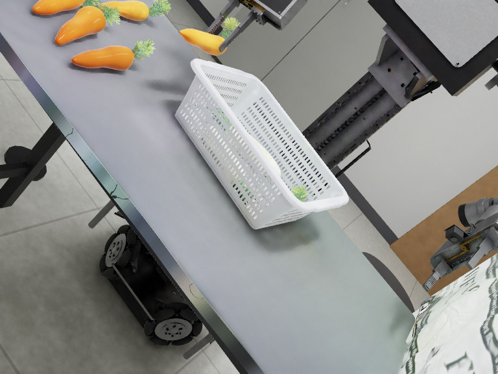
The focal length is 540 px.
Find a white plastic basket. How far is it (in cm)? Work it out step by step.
Location: (284, 209)
Edge pixels: (190, 66), (304, 216)
Span in the image = √((304 − 190)² + (216 − 66)²) = 188 px
Real span ≈ 33.1 cm
Depth = focal length × real span / span in the image = 540 × 33.1 / 188 = 95.1 cm
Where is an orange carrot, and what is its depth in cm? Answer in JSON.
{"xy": [194, 35], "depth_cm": 93.9}
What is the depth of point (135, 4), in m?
1.126
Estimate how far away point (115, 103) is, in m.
0.880
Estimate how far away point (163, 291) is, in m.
1.616
